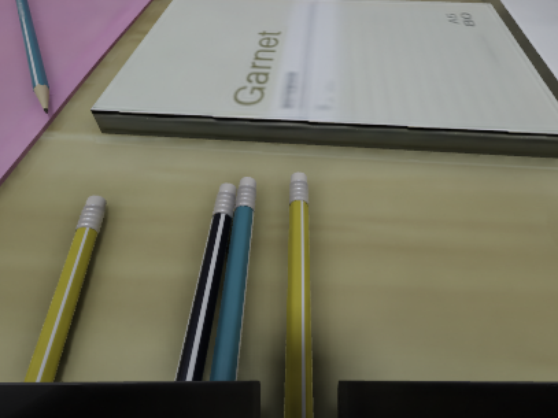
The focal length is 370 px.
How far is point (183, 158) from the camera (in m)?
0.16
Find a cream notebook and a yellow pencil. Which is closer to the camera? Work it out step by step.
Cream notebook: pixel (339, 100), depth ~ 16.6 cm
Yellow pencil: pixel (300, 318), depth ~ 10.5 cm
Comparison: 10.5 < 16.6
Answer: yellow pencil
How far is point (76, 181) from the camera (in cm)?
15.0
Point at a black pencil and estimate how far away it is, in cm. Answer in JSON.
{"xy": [210, 278], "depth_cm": 11.3}
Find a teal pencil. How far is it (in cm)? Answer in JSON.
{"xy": [244, 199], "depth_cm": 13.5}
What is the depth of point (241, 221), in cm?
12.8
